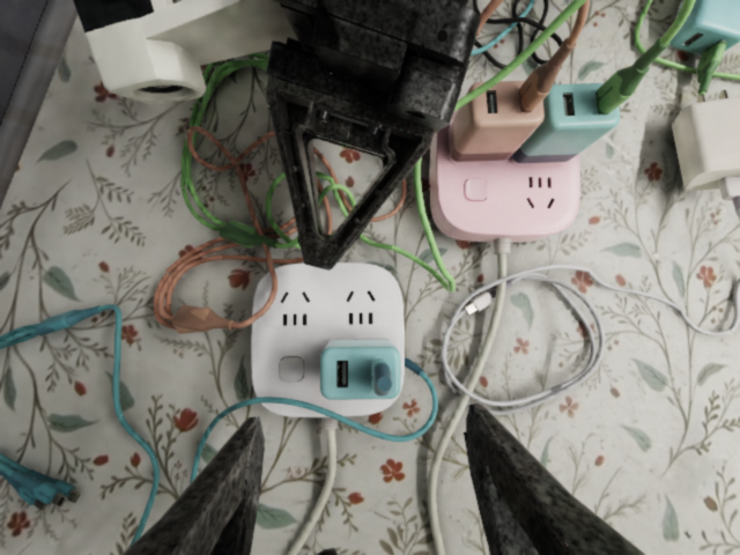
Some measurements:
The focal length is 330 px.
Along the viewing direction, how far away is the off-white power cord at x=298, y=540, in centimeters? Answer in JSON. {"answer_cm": 22.1}
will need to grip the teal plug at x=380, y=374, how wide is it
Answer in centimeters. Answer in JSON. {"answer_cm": 4.0}
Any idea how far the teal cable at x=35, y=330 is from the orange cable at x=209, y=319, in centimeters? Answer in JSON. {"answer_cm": 13.7}
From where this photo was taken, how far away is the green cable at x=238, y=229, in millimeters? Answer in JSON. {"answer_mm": 229}
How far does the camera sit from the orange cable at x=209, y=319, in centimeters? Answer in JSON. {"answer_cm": 19.6}
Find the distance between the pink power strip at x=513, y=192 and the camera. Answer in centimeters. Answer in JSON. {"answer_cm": 22.0}
